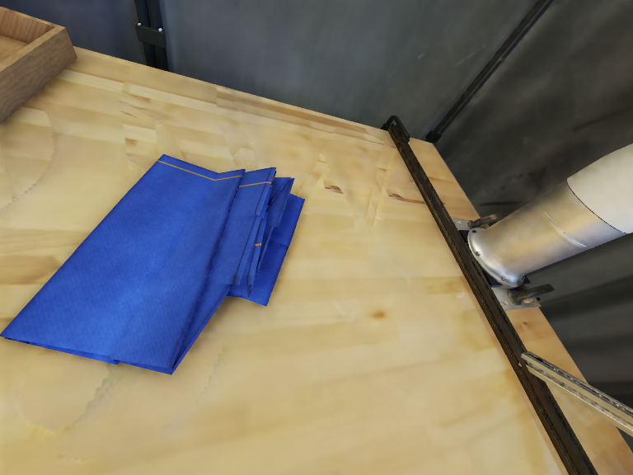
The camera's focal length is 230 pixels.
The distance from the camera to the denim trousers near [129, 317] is 205 mm.
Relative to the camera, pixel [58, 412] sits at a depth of 169 mm.
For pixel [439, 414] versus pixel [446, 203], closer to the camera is pixel [439, 414].
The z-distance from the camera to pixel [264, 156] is 392 mm.
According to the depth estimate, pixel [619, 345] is 533 mm from the camera.
